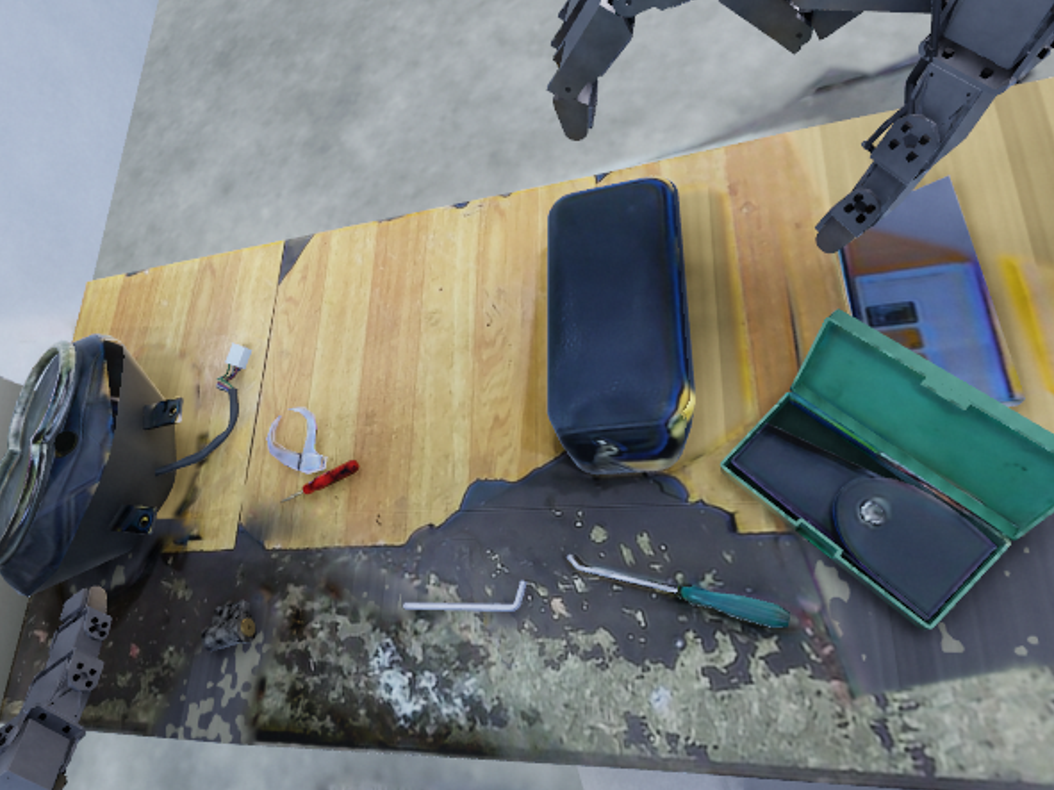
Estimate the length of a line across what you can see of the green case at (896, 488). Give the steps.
Physical span ≈ 12.3 cm
Edges: (840, 566), (971, 385)
Span in the image = √((971 − 840)² + (566 − 385)²) = 223 px
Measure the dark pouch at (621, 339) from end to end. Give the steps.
Physical span ≈ 21.4 cm
Edges: (621, 182), (621, 472)
Span in the image = 472 − 182 = 290 px
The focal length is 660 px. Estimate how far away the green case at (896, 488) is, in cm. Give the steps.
Distance = focal length × physical span ÷ span in the image = 660 × 12.3 ÷ 223 = 36.4 cm
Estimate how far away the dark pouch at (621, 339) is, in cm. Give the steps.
Distance = focal length × physical span ÷ span in the image = 660 × 21.4 ÷ 290 = 48.7 cm
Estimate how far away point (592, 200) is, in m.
0.49
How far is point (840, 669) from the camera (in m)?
0.39
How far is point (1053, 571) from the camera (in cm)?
36.7
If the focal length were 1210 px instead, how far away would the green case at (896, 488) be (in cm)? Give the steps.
Distance = focal length × physical span ÷ span in the image = 1210 × 12.3 ÷ 223 = 66.7 cm
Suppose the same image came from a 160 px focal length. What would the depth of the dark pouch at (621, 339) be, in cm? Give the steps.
Distance = focal length × physical span ÷ span in the image = 160 × 21.4 ÷ 290 = 11.8 cm
